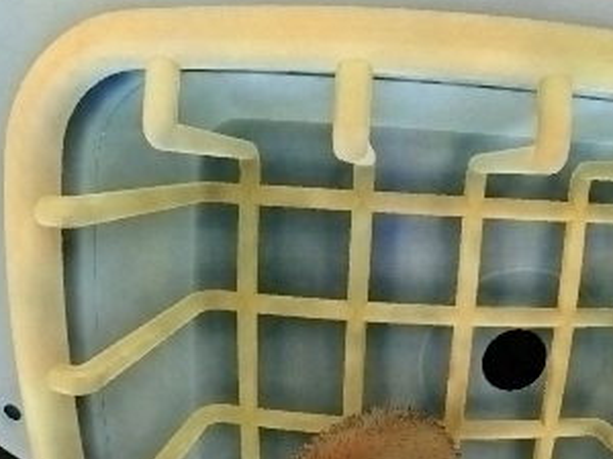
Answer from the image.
[request] Find the distance between pixel (513, 292) and the camera. Roughly is fine.
[reply] roughly 12cm
[request] Tell me if pixel (436, 21) is nearer to the camera than 3cm. (Y/N)
[reply] N
[request] Estimate the distance that separates pixel (184, 1) and pixel (470, 225). Roughly is fine.
[reply] roughly 7cm
[request] Distance from pixel (436, 21) to pixel (195, 376)? Roughly is fine.
[reply] roughly 11cm
[request] Which sits further from the lens, pixel (470, 225) or pixel (184, 1)?
[reply] pixel (470, 225)
[request] In this image, which is closer: pixel (195, 376) or pixel (101, 121)?
[reply] pixel (101, 121)
